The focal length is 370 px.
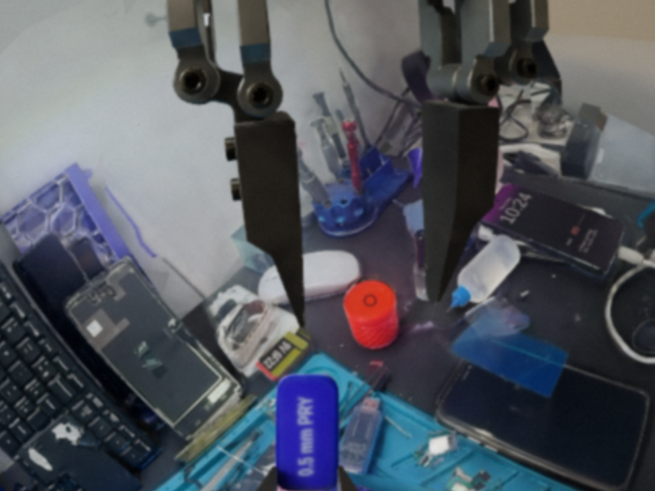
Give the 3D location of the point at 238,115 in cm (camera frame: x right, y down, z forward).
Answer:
(-1.9, -2.8, 7.4)

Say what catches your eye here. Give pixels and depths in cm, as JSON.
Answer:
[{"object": "black phone", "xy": [586, 429], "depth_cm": 18.8}]

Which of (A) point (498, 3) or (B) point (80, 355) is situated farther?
(B) point (80, 355)

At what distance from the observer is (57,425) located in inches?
8.63

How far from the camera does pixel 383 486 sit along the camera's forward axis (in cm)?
21.4

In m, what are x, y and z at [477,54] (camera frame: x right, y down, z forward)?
(0.034, -0.042, 0.071)

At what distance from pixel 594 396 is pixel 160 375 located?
0.33 meters

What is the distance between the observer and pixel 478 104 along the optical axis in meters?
0.08

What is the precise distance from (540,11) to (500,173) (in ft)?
1.26

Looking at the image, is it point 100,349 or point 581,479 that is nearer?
point 581,479

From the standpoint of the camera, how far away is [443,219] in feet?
0.32

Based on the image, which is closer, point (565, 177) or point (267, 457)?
point (267, 457)

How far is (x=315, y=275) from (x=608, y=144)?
0.48 m

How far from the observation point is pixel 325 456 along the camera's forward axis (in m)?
0.12

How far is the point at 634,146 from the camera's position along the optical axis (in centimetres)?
41.4

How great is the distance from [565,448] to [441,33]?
24.9cm

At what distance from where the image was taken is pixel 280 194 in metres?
0.08

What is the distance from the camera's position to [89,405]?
23.8 cm
